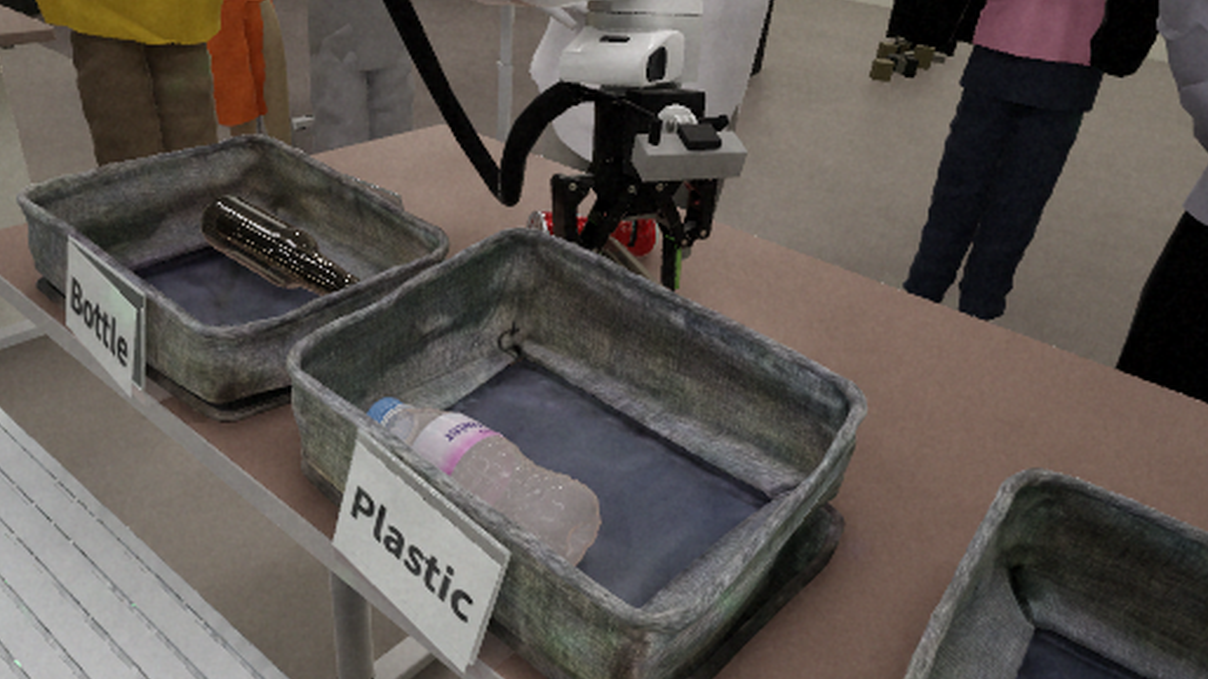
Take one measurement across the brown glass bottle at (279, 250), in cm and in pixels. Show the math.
Real span ≈ 4.9 cm
Edge pixels: (265, 276), (293, 225)
Apparent span = √((293 − 265)² + (276 − 225)²) = 58 px
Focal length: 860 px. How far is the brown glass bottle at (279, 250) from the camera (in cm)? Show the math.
Depth = focal length × real span / apparent span = 860 × 4.9 / 58 = 72.7 cm
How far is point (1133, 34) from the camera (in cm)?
197.4
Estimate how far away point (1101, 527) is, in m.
0.470
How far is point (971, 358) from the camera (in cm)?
75.9
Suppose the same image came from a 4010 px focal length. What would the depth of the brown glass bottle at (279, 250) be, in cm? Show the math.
Depth = focal length × real span / apparent span = 4010 × 4.9 / 58 = 338.8 cm
